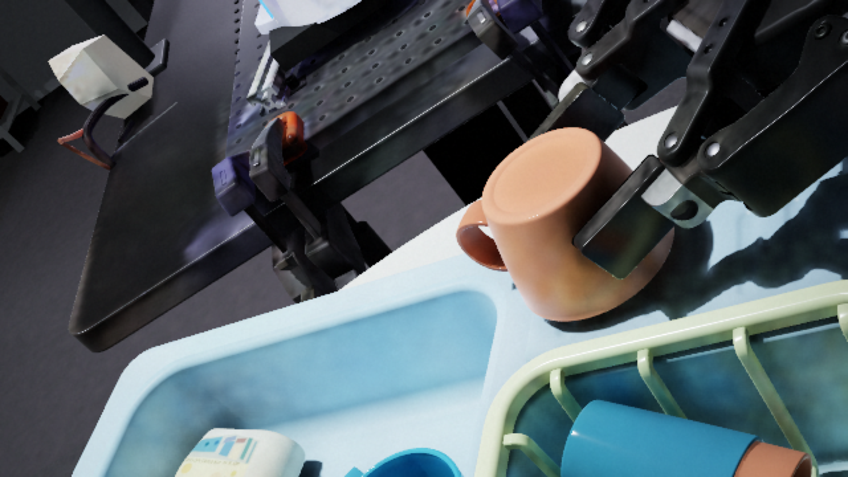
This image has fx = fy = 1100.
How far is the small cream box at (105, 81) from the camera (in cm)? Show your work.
True size: about 9.0 cm
Opposite edges: (69, 49), (137, 108)
Size in the image = sqrt((137 - 69)^2 + (108 - 49)^2) = 90 px
Depth = focal length * true size / size in the image = 1100 * 9.0 / 90 = 110.0 cm
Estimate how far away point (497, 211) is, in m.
0.36
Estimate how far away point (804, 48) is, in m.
0.30
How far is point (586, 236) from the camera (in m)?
0.34
